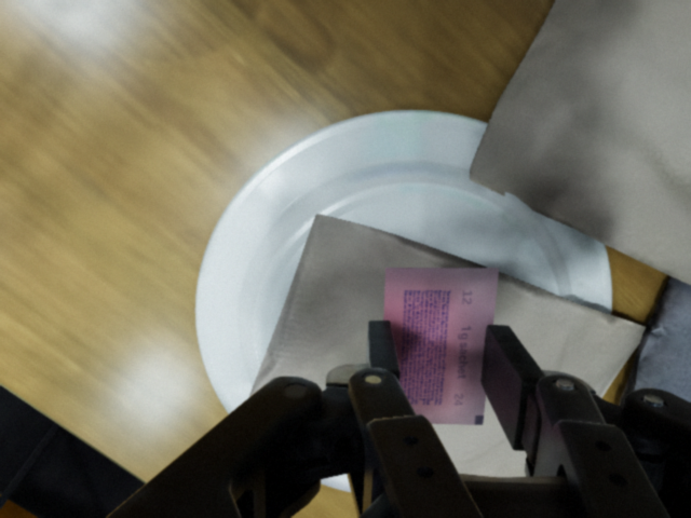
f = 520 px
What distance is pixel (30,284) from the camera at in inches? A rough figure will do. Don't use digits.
nine inches
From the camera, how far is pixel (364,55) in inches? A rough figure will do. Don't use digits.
eight inches
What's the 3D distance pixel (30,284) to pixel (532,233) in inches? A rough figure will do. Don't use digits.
nine inches
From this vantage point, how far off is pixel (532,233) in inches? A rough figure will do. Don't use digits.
nine inches
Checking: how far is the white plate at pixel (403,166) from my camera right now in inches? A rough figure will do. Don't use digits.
eight inches
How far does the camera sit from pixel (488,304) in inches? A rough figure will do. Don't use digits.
six inches
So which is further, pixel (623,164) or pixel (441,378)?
pixel (623,164)
